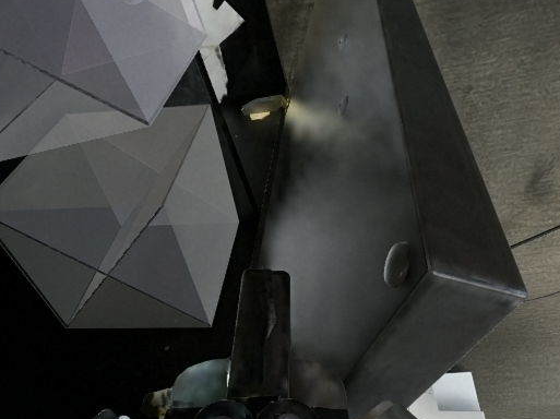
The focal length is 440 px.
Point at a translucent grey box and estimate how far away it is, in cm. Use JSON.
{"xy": [91, 234], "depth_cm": 38.5}
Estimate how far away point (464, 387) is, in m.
1.52
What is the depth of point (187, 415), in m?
0.09
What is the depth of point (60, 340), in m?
0.45
